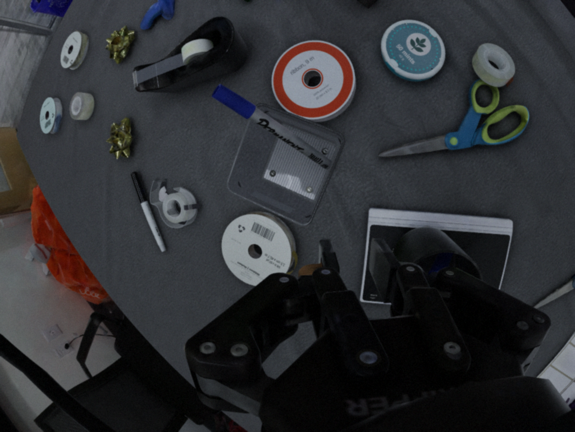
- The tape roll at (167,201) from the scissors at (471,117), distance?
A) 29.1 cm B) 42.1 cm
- B
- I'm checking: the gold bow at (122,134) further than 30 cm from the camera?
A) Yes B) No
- A
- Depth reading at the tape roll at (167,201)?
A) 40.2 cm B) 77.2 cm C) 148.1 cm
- A
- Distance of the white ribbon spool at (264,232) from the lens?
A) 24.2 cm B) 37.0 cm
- B
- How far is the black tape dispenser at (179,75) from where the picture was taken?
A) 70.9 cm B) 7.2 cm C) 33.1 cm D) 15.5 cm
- C
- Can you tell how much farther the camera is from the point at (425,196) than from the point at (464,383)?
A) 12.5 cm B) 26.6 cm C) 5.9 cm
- B
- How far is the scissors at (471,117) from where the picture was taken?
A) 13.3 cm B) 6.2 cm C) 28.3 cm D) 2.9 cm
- C
